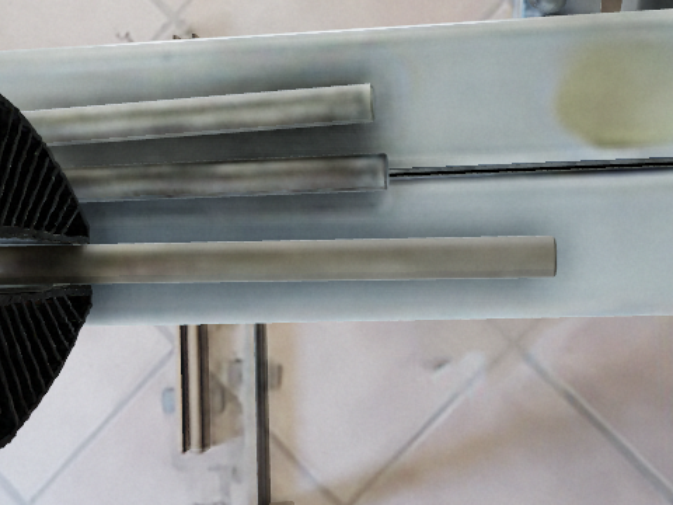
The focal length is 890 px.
The brown rod at (166, 185) sits 7.8 inches from the camera.
Measured in 3D, the distance from the short rod at (311, 107) to the surface at (610, 470) is 39.9 inches.
Looking at the surface at (211, 218) and the surface at (484, 254), what sits nearer the lens is the surface at (484, 254).
A string stretched from the brown rod at (166, 185) to the surface at (124, 465) would measure 41.8 inches.
Between the surface at (124, 465) and the short rod at (311, 107), the one more in the foreground is the short rod at (311, 107).
